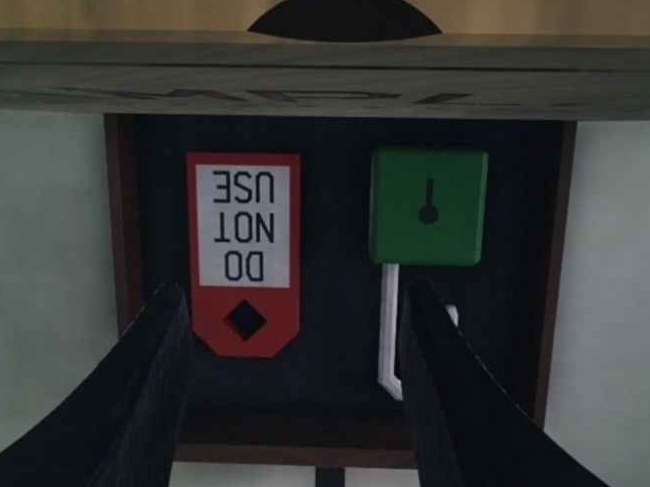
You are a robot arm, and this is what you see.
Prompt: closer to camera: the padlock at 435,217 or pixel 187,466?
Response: the padlock at 435,217

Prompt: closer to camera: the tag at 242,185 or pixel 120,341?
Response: pixel 120,341

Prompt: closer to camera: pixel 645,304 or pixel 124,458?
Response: pixel 124,458

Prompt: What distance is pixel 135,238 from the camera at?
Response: 193 millimetres

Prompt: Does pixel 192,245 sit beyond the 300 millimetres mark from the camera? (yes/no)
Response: no

